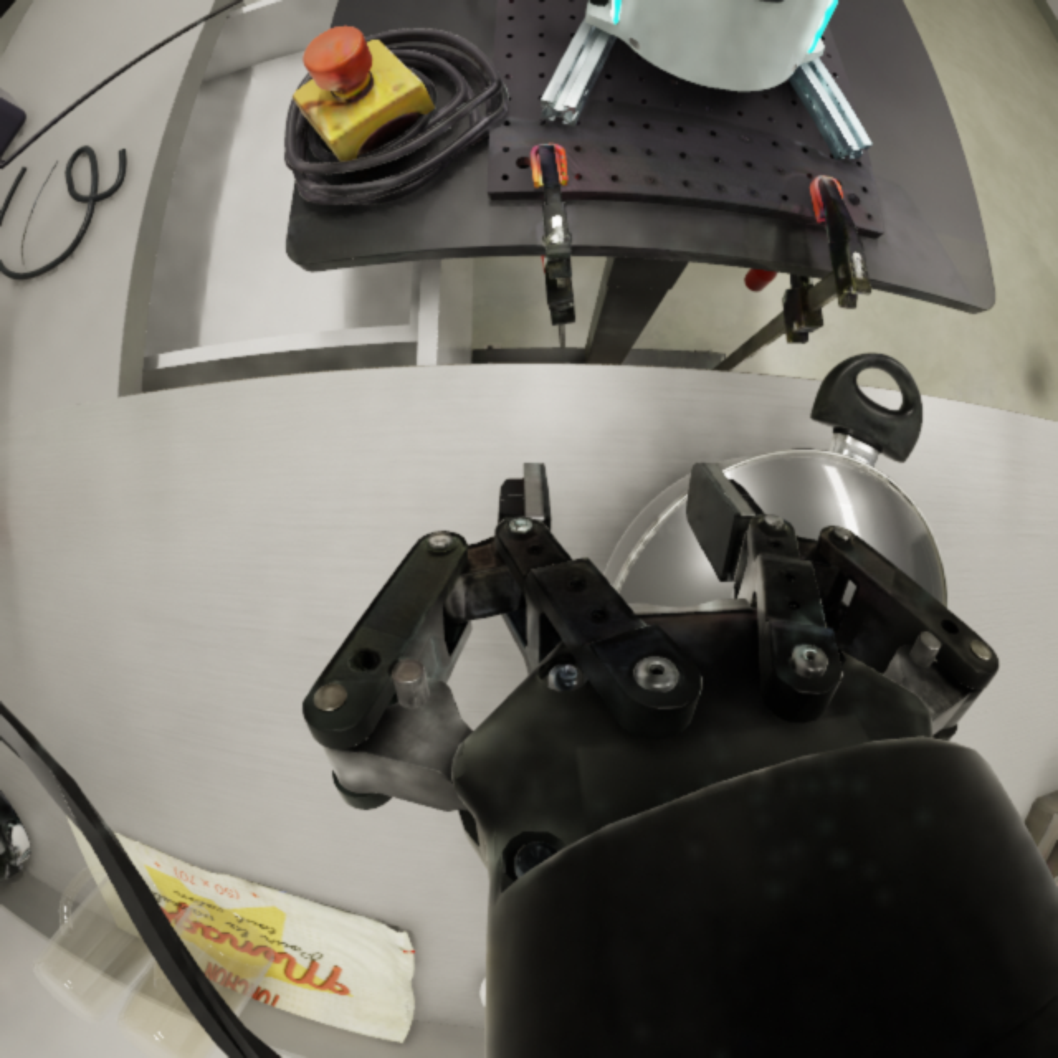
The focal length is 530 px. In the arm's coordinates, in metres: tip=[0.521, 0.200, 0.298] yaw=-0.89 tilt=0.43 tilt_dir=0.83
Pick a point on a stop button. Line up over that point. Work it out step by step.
Stop button: pixel (364, 114)
Spot straight below the gripper: (580, 475)
Gap right in the image ≈ -0.143 m
Gap up in the image ≈ 0.252 m
Image right, in the arm's axes = (cos(yaw), sin(yaw)) = (cos(-0.89), sin(-0.89)) = (0.629, -0.777)
Image up, in the arm's axes = (-sin(yaw), cos(yaw)) = (0.777, 0.629)
Move = gap right * image right + gap up * image up = -0.143 * (0.629, -0.777) + 0.252 * (0.777, 0.629) = (0.106, 0.270) m
Goal = tip + move = (0.521, 0.200) + (0.106, 0.270) = (0.627, 0.470) m
Distance to move = sqrt(0.106^2 + 0.270^2) = 0.290 m
Lined up before the move (within 0.02 m)? 0.290 >= 0.02, so no
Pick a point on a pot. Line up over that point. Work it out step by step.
Pot: pixel (890, 435)
Spot straight below the gripper: (580, 475)
Gap right in the image ≈ 0.189 m
Gap up in the image ≈ 0.031 m
Image right, in the arm's axes = (cos(yaw), sin(yaw)) = (cos(-0.89), sin(-0.89)) = (0.629, -0.777)
Image up, in the arm's axes = (-sin(yaw), cos(yaw)) = (0.777, 0.629)
Move = gap right * image right + gap up * image up = 0.189 * (0.629, -0.777) + 0.031 * (0.777, 0.629) = (0.143, -0.127) m
Goal = tip + move = (0.521, 0.200) + (0.143, -0.127) = (0.664, 0.073) m
Distance to move = sqrt(0.143^2 + (-0.127)^2) = 0.191 m
Lined up before the move (within 0.02 m)? 0.191 >= 0.02, so no
